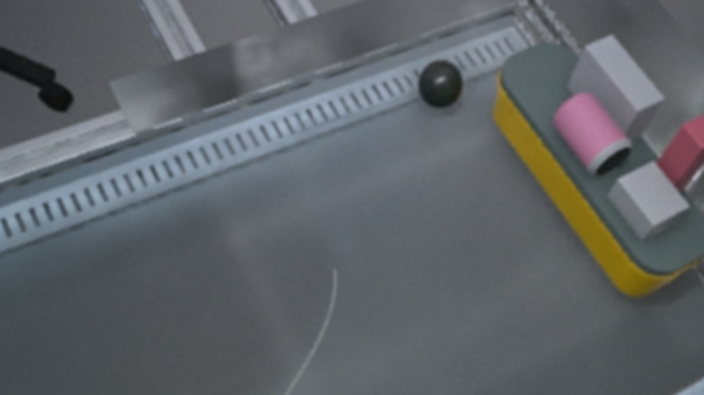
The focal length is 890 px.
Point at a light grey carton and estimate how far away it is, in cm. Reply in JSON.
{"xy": [639, 202], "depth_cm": 66.6}
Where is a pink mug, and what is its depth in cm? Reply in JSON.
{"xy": [595, 123], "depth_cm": 67.8}
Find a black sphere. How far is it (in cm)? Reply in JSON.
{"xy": [447, 87], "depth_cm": 76.0}
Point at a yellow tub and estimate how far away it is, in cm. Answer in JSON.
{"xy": [624, 278], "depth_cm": 71.0}
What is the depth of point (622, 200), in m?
0.680
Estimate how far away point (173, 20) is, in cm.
80.6
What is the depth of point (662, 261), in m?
0.677
